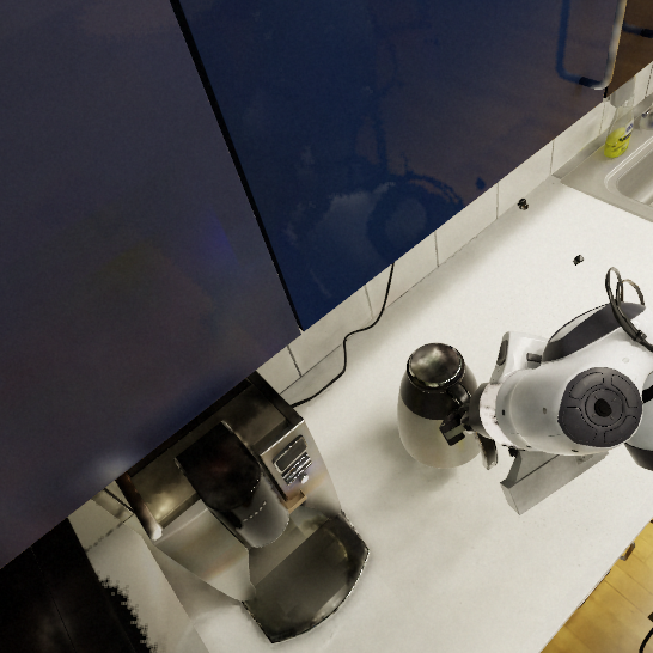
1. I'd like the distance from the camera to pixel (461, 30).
42.4 cm.
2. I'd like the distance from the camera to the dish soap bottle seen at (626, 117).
130.6 cm.
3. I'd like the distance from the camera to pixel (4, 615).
64.4 cm.
